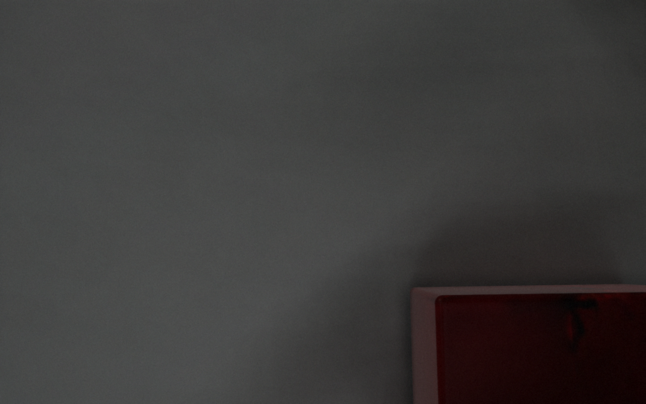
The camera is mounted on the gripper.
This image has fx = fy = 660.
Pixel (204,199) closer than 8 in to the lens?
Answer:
Yes
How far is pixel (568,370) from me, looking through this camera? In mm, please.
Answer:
103 mm
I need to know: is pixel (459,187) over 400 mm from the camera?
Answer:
No
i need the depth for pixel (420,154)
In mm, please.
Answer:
157 mm
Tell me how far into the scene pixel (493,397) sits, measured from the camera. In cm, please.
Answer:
10.3 cm
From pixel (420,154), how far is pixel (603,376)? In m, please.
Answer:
0.070 m
